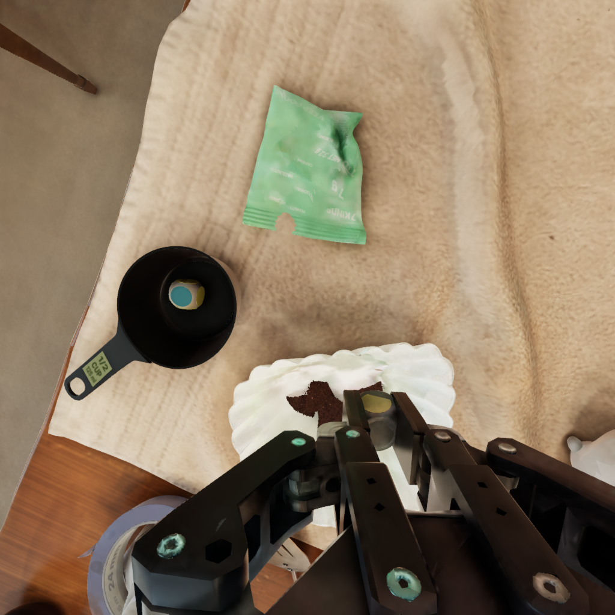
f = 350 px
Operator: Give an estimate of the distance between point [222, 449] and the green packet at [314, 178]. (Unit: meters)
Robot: 0.23 m
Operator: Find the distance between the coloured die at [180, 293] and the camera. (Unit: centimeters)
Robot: 25 cm
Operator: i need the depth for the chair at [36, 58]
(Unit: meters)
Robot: 0.77 m
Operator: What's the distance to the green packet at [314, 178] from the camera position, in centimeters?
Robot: 23 cm
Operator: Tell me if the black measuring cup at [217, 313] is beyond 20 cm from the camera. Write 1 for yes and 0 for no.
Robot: 1
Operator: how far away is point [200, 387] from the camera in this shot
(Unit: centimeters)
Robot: 29 cm
